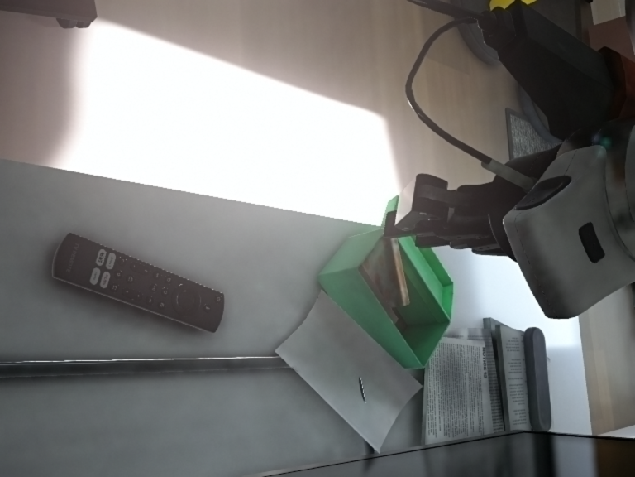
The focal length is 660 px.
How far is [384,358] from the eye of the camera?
710mm

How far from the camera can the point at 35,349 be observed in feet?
1.643

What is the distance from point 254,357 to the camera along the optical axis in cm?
62.6

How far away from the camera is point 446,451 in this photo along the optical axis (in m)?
0.671

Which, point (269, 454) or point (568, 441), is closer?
point (269, 454)

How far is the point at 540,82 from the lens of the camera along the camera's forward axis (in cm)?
38.7

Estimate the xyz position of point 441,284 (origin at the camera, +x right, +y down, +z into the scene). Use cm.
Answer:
(15.4, 5.7, 81.8)

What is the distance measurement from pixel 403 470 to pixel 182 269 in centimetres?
26.4

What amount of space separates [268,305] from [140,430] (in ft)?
0.575

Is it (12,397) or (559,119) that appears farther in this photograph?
(12,397)

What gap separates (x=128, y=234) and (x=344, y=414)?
27.9cm

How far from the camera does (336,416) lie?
694mm

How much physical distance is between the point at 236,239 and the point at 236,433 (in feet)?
0.600

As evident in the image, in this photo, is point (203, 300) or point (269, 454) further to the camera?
point (269, 454)

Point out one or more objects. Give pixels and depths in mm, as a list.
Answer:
- black tv remote [163, 298]: 561 mm
- curled white paper [323, 354]: 679 mm
- dark grey rounded bar [542, 409]: 878 mm

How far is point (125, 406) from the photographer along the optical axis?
54.0cm

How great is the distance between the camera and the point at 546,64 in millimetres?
379

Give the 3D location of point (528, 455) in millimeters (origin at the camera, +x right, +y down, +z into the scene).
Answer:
(204, 210, 634)
